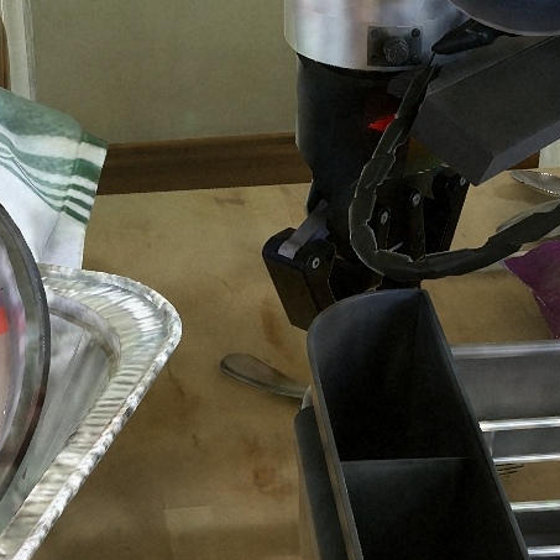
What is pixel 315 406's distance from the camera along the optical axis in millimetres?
568

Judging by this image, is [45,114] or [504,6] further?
[45,114]

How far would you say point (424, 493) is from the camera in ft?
1.76

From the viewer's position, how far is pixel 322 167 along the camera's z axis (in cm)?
70.1

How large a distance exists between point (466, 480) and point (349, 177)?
7.95 inches

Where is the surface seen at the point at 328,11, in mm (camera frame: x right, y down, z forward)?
(21, -116, 657)

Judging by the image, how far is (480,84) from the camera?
63.8cm

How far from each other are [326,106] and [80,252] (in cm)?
12.9

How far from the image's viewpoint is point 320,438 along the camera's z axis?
56.6cm

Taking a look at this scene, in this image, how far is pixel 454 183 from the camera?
76.9 cm

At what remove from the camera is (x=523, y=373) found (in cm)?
65.4

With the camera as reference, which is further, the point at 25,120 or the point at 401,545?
the point at 25,120

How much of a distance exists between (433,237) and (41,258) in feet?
0.69

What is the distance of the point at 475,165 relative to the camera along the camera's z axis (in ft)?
2.02

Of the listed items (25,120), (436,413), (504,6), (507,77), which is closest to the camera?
(504,6)

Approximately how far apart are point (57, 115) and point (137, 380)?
34.8cm

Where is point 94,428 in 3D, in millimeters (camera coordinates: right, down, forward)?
(-51, 40, 415)
